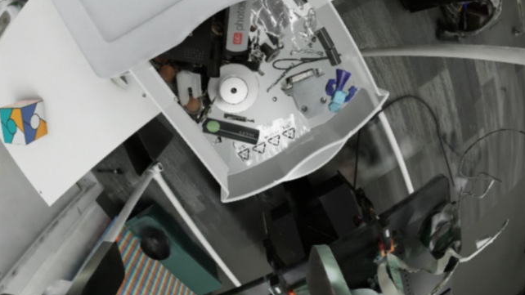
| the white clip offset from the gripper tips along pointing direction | 112 mm |
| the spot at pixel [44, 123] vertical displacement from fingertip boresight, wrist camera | Up by 15 mm |
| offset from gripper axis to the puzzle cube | Left by 299 mm, up by 32 mm |
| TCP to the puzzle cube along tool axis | 192 mm |
